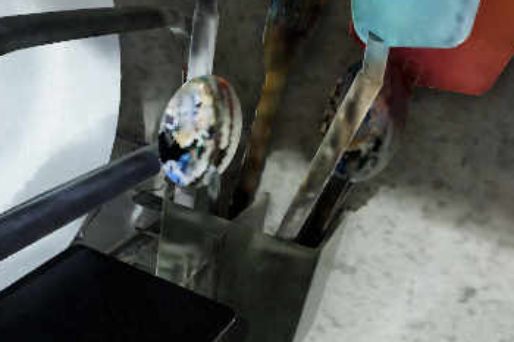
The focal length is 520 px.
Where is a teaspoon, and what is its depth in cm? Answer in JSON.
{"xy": [197, 116], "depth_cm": 22.5}
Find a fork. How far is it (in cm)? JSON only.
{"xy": [275, 62], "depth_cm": 25.3}
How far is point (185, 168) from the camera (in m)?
0.237
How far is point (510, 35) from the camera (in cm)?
22.0
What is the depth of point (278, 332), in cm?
27.9
